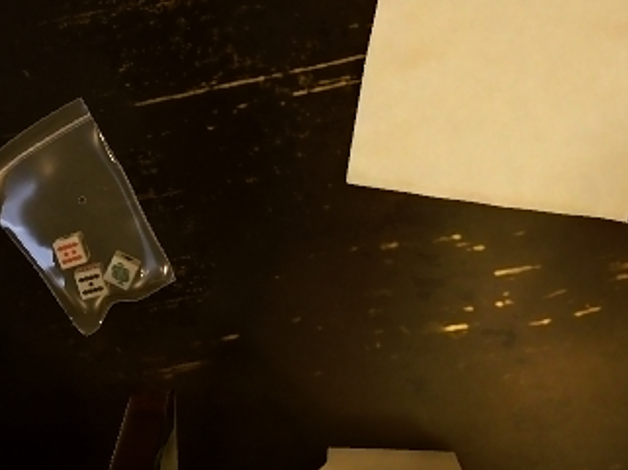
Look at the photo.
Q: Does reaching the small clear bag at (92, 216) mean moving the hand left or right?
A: left
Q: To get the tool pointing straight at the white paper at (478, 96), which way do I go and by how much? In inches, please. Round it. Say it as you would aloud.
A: right by four inches, up by one inch
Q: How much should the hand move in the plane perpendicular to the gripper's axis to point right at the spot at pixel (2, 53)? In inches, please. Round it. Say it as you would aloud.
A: left by seven inches, up by two inches
